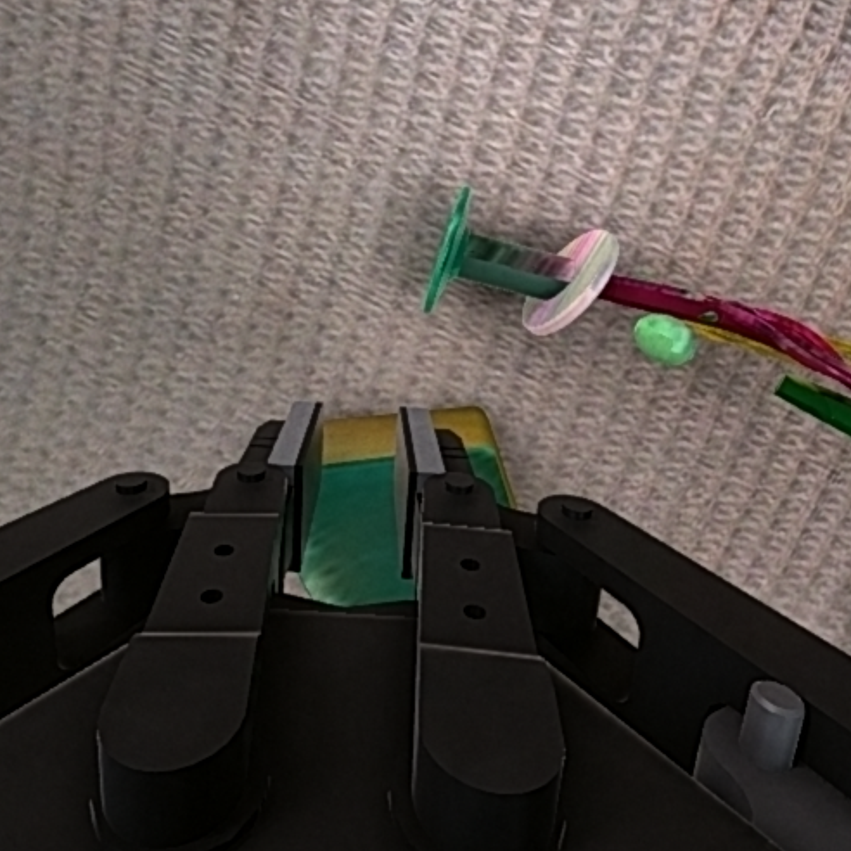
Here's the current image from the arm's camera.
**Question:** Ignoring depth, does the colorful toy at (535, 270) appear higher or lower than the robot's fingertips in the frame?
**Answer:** The colorful toy at (535, 270) is higher in the frame.

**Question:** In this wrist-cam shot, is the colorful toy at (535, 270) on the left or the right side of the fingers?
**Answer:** Right, as far as I can tell.

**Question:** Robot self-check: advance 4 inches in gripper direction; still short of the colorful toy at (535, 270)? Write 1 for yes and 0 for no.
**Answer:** 0

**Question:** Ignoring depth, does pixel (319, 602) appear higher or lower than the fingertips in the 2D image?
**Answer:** Pixel (319, 602) is lower in the 2D image.

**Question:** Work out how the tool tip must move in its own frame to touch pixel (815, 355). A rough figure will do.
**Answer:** Move the gripper 4 inches right, 1 inch up and 1 inch forward.

